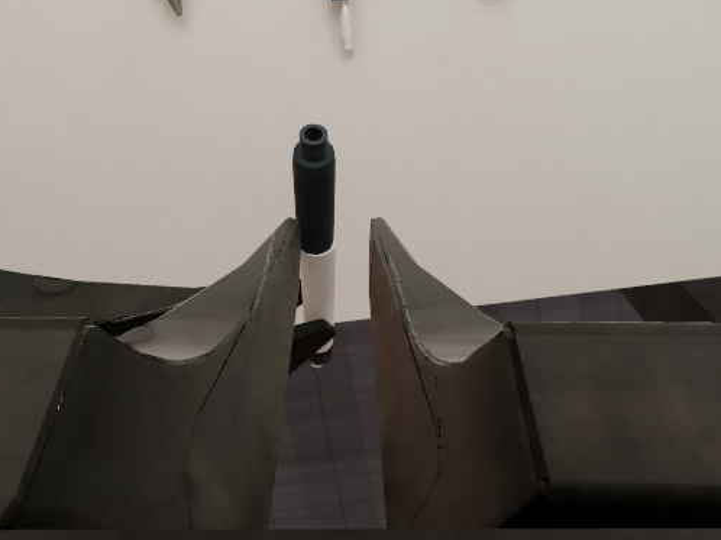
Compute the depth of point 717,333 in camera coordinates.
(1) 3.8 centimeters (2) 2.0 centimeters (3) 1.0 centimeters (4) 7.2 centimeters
(1)

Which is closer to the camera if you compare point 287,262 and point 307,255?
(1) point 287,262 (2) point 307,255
(1)

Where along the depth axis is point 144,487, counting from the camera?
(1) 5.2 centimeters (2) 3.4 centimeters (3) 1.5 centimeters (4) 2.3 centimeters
(1)

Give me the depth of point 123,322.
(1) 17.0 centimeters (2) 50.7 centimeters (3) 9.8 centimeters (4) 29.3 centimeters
(1)

